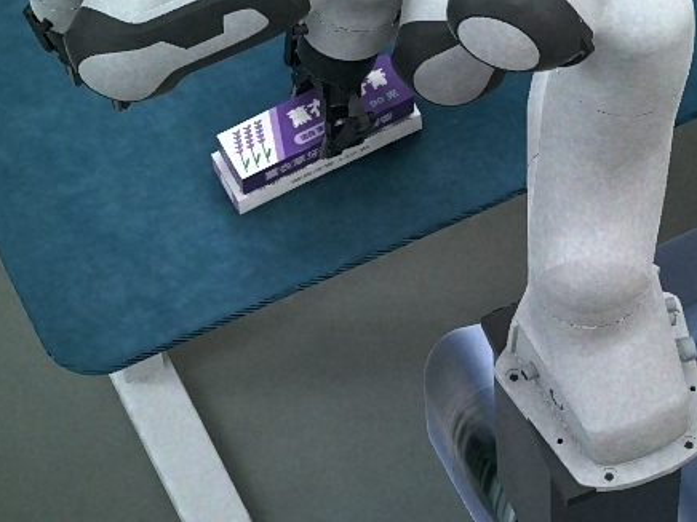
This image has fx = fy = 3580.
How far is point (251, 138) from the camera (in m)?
3.390
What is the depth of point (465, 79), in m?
3.133
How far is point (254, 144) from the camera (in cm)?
338.7
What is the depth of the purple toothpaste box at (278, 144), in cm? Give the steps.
Actual size: about 6.3 cm
Edge pixels: (263, 112), (292, 172)
Size in pixels = sqrt((292 - 263)^2 + (172 - 112)^2) = 67 px
Distance from the camera = focal length * actual size / size in pixels = 3580 * 6.3 / 67 = 336.6 cm
